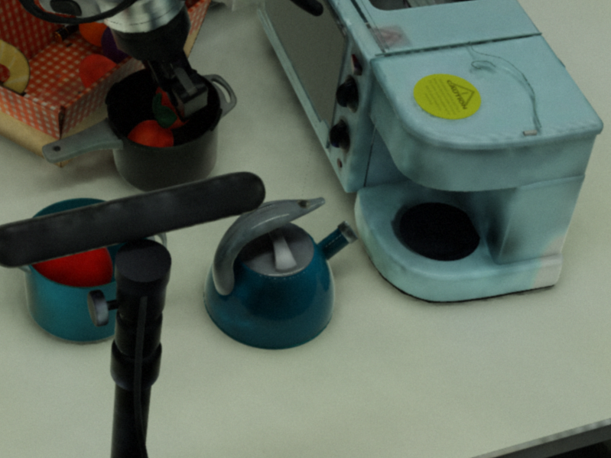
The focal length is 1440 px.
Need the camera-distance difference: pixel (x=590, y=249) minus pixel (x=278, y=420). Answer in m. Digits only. 0.20
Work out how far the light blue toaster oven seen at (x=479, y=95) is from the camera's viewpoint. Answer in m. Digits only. 1.31
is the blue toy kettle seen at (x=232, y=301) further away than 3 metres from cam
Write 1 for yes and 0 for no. 0
